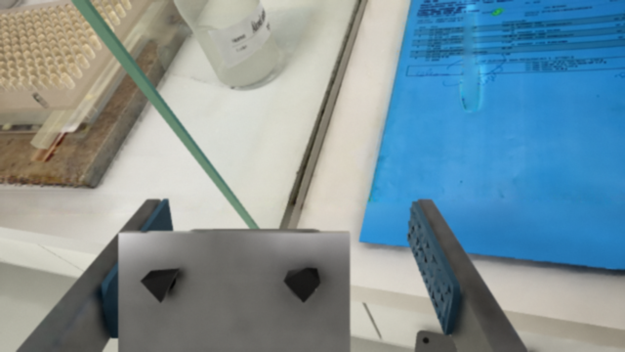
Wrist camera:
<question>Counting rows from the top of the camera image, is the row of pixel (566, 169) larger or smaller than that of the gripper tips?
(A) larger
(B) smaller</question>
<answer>B</answer>
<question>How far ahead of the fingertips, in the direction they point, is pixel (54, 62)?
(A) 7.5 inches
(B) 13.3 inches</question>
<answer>B</answer>
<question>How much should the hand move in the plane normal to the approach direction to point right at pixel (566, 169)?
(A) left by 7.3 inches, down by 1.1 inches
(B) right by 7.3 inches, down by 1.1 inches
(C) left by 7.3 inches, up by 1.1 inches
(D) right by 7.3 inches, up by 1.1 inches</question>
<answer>B</answer>
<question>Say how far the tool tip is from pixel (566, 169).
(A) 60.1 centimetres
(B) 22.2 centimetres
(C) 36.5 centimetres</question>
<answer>B</answer>
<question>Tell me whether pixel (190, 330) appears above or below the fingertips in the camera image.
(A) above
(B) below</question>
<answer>B</answer>
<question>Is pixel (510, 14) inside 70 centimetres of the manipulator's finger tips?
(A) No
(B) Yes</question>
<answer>B</answer>
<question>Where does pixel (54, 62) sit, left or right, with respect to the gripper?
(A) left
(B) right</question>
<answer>A</answer>
